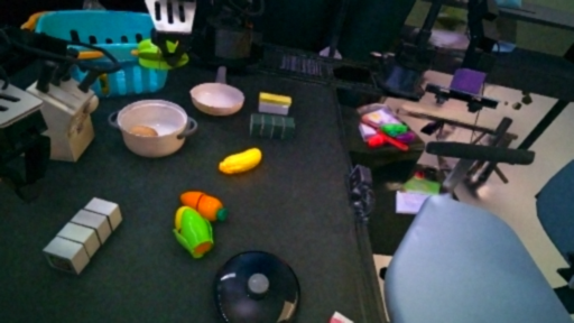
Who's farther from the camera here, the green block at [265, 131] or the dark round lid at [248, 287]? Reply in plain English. Farther: the green block
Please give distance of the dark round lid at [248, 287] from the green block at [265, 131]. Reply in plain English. It's about 34.5 cm.
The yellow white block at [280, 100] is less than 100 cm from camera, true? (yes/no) Yes.
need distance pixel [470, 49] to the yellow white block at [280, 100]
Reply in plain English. ~41.1 cm
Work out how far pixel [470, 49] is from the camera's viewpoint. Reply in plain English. The camera is 64.2 cm from pixel [470, 49].
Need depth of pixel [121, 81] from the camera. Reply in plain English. Pixel [121, 81] sits about 73.0 cm away.
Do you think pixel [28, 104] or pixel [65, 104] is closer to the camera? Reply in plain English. Closer: pixel [28, 104]
